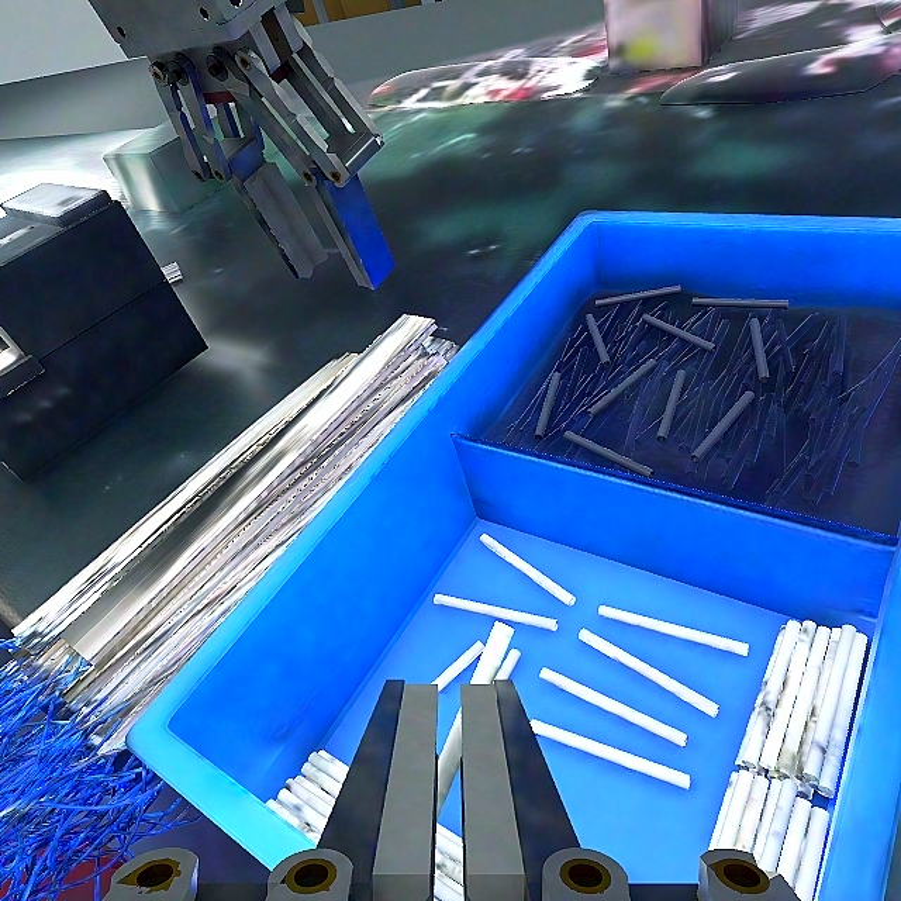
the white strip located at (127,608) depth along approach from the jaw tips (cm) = 15.6
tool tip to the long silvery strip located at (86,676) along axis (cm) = 14.2
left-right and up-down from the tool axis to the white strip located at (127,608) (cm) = left: 14.8, then down: 2.0
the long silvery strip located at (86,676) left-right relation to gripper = left
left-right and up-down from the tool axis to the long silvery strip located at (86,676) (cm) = left: 16.0, then down: 4.6
